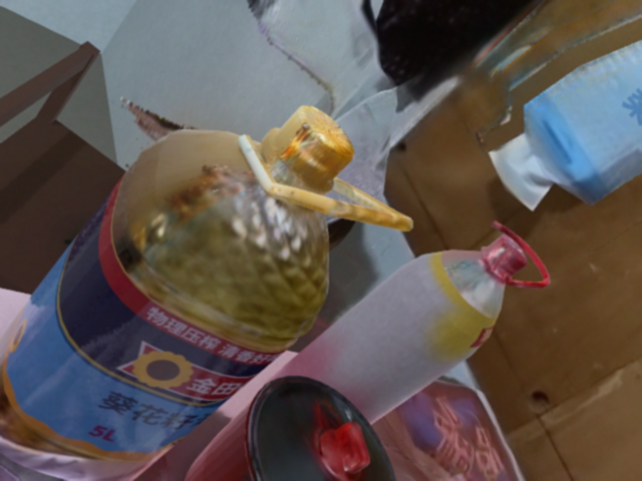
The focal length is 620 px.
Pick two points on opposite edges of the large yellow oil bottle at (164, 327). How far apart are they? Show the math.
Real size ≈ 15.3 cm
Edge pixels: (64, 251), (242, 387)
Size in pixels = sqrt((242 - 64)^2 + (387 - 251)^2) = 224 px
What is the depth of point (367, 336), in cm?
57.4
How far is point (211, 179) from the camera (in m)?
0.366
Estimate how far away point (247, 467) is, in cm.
46.2
